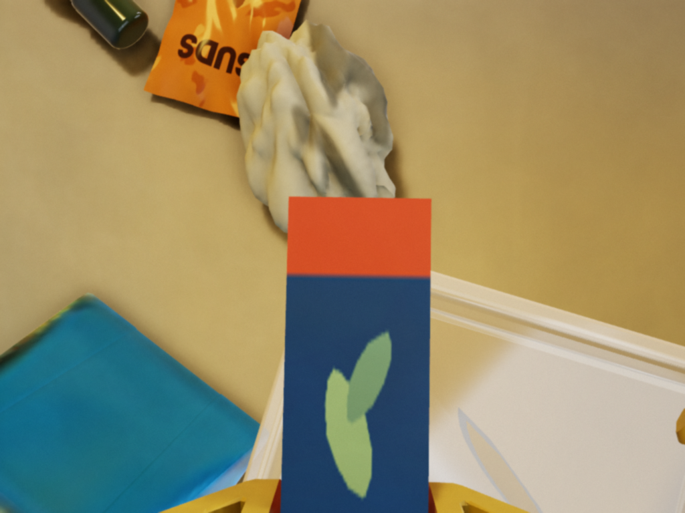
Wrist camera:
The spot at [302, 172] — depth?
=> 16.8 centimeters.
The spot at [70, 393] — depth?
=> 15.2 centimeters.
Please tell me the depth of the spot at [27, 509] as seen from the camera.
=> 12.3 centimeters.
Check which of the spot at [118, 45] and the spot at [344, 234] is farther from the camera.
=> The spot at [118, 45].
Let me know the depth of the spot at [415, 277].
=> 7.7 centimeters.
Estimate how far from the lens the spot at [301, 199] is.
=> 7.8 centimeters.
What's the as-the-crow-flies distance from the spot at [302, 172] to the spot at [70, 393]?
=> 8.8 centimeters.
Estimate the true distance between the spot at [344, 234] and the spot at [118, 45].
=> 15.2 centimeters.
